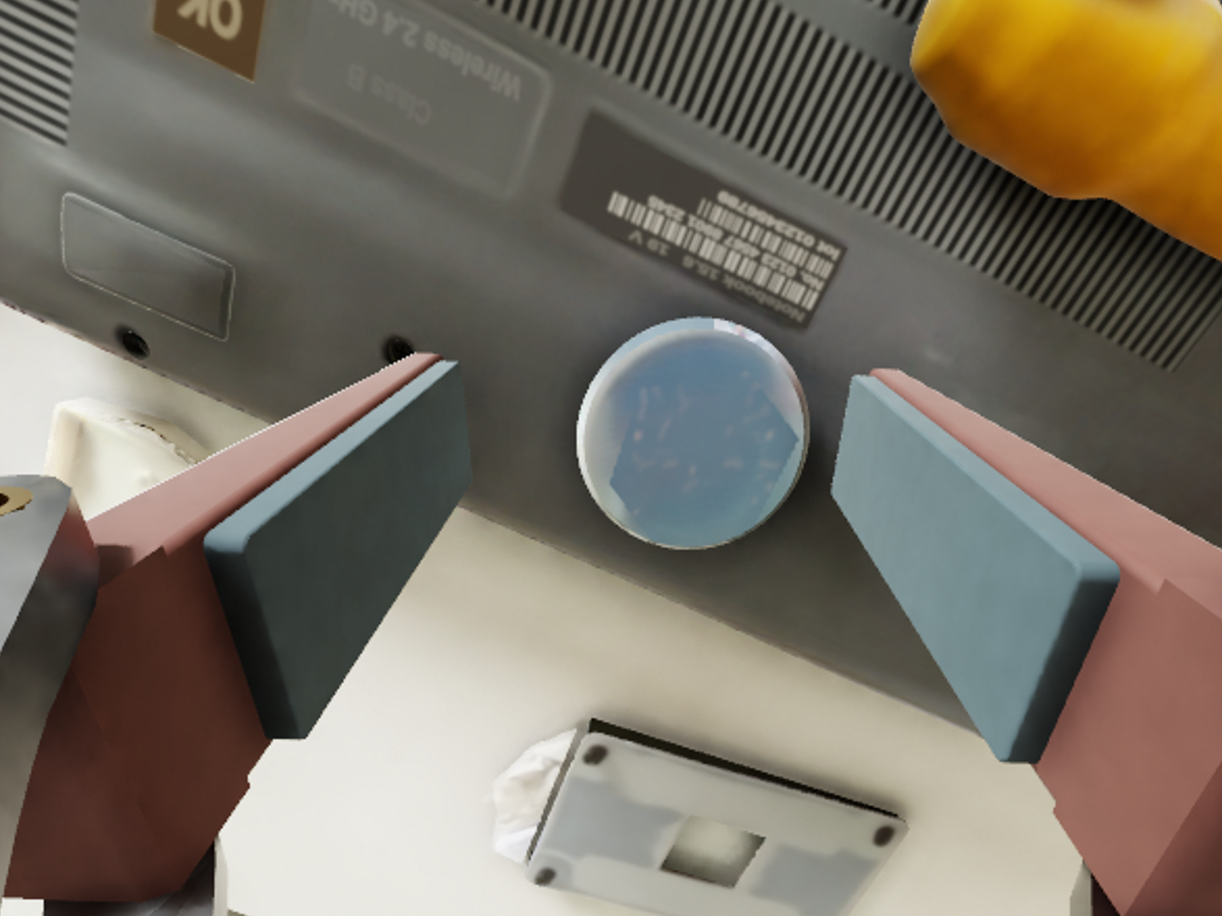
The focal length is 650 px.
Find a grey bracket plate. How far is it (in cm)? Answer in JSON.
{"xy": [633, 779], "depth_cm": 19.0}
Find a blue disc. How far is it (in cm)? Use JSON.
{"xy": [715, 415], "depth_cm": 11.7}
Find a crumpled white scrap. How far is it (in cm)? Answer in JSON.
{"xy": [508, 837], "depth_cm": 20.5}
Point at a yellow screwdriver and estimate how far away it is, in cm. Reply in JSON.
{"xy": [1204, 169], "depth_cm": 8.8}
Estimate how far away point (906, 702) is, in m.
0.158
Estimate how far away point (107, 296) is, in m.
0.124
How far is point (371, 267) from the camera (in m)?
0.118
